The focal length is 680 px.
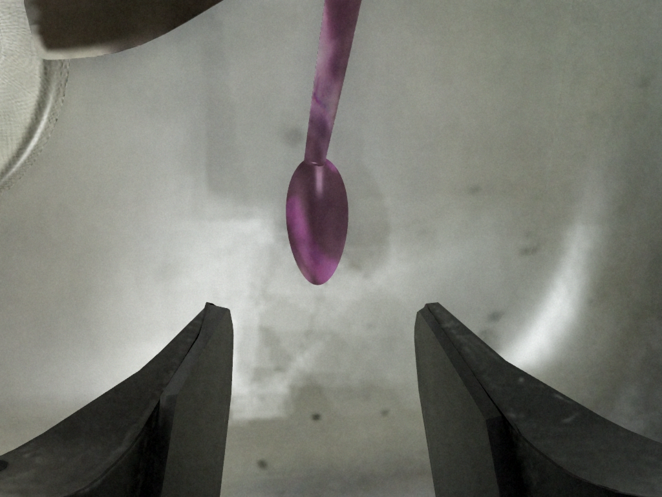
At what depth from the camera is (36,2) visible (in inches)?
6.78

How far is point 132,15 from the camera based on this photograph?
0.569ft

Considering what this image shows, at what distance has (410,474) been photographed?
22.8 cm

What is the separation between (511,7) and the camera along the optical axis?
18.6 cm

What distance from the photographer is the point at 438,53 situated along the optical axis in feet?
0.624

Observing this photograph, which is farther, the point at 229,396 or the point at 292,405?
the point at 292,405

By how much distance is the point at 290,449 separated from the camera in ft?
0.754

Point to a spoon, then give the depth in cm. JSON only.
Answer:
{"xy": [317, 215], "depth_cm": 20.3}

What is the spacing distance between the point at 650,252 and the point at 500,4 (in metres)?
0.085

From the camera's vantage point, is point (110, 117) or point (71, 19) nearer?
point (71, 19)

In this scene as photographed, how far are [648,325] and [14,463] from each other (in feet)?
0.606

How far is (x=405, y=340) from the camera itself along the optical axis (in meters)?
0.221

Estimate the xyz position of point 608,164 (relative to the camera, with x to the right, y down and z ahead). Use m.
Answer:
(0.082, -0.025, 0.199)

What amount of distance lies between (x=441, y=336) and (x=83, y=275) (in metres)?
0.133

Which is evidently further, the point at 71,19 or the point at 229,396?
the point at 71,19

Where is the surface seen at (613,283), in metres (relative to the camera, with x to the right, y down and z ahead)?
(0.087, 0.011, 0.209)

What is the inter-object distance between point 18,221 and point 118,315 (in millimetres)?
41

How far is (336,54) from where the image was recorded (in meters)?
0.186
